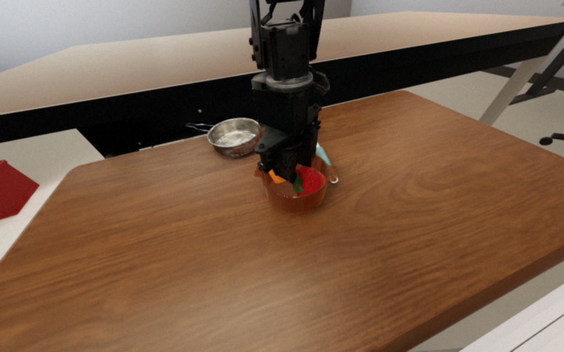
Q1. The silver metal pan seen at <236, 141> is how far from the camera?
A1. Somewhere near 0.355 metres.

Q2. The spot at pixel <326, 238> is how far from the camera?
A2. Somewhere near 0.205 metres.

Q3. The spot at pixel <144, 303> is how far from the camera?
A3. Somewhere near 0.173 metres.

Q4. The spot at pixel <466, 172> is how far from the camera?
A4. Somewhere near 0.259 metres.

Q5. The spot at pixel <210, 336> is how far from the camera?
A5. Somewhere near 0.152 metres.

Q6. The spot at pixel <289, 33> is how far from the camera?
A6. Somewhere near 0.123 metres.

